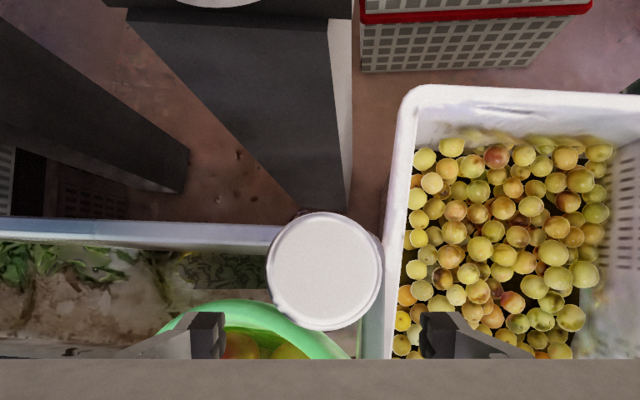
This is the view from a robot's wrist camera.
[INFO] depth at the point at column 50, row 197: 84.0 centimetres
[INFO] the leaf located at column 88, row 256-the point at column 67, row 159 closer to camera: The leaf located at column 88, row 256
[INFO] the point at column 1, row 189 observed depth: 81.6 centimetres
[INFO] distance from camera to the point at column 308, row 256: 20.4 centimetres
[INFO] the leaf located at column 88, row 256 ↔ the point at column 1, row 189 distance: 60.3 centimetres
[INFO] the point at column 486, row 25 farther than the point at column 3, row 277 by: 51.3 centimetres
